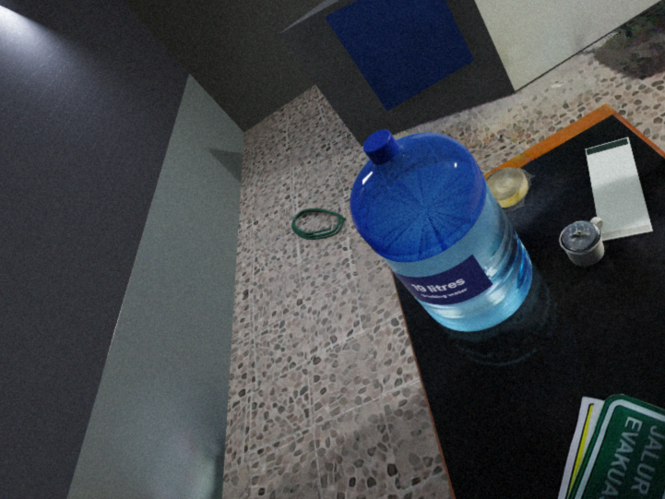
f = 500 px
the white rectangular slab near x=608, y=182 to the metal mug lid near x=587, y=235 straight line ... 213 millimetres
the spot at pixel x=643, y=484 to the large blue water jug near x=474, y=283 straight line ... 407 millimetres
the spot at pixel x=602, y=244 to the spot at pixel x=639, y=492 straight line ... 465 millimetres
